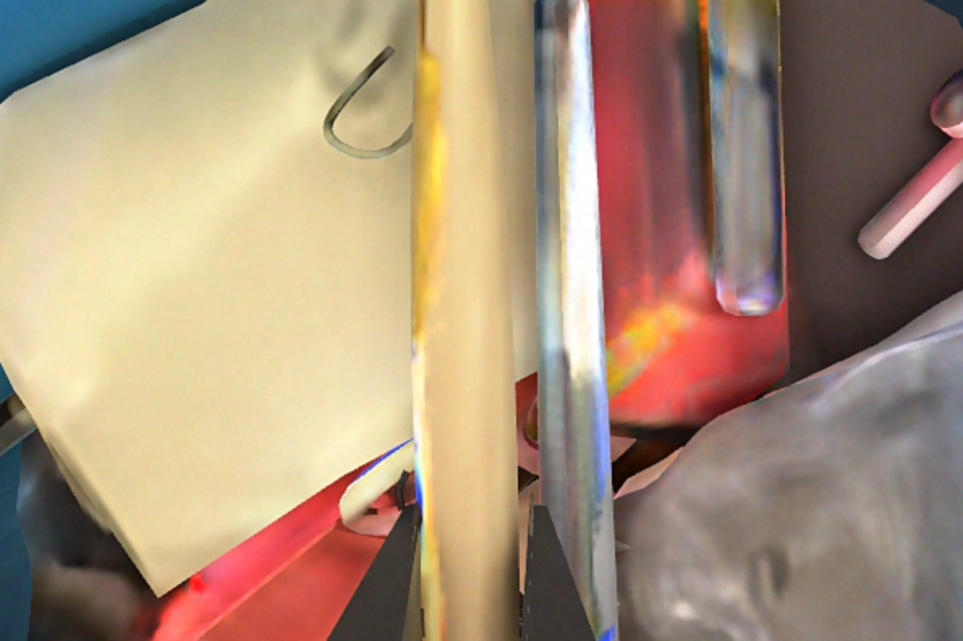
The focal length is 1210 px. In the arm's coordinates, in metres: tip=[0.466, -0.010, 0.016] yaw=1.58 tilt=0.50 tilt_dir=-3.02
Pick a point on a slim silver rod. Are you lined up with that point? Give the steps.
Slim silver rod: at (565, 217)
Spot straight below the gripper: (517, 415)
Error right in the image ≈ 0.008 m
Error up in the image ≈ 0.029 m
Image right, in the arm's axes = (cos(yaw), sin(yaw)) = (cos(1.58), sin(1.58)) = (-0.009, 1.000)
Image up, in the arm's axes = (-sin(yaw), cos(yaw)) = (-1.000, -0.009)
Move = error right × image right + error up × image up = 0.008 × (-0.009, 1.000) + 0.029 × (-1.000, -0.009) = (-0.029, 0.008) m
Goal = tip + move = (0.466, -0.010) + (-0.029, 0.008) = (0.437, -0.002) m
Distance to move = √((-0.029)² + 0.008²) = 0.030 m
Lined up (within 0.02 m)? 0.030 ≥ 0.02, so no
